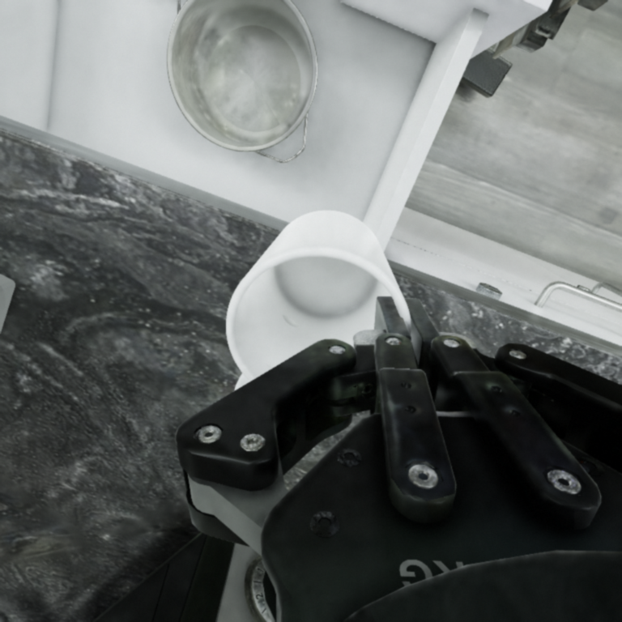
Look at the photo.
### which of the spot at pixel (70, 127) and the spot at pixel (146, 492) does the camera see from farther away
The spot at pixel (70, 127), it's more distant.

### Which one is deeper in the image, the spot at pixel (312, 221) or the silver pot at pixel (238, 73)?
The silver pot at pixel (238, 73) sits farther back.

### Say which is nearer to the lens: the spot at pixel (124, 621) or the spot at pixel (112, 123).
It looks like the spot at pixel (124, 621) is nearer.

### What's the range from the camera to the spot at pixel (604, 480)?
Looks like 81 millimetres.

### What is the distance between the camera and the spot at pixel (600, 405)?
That's 101 millimetres.

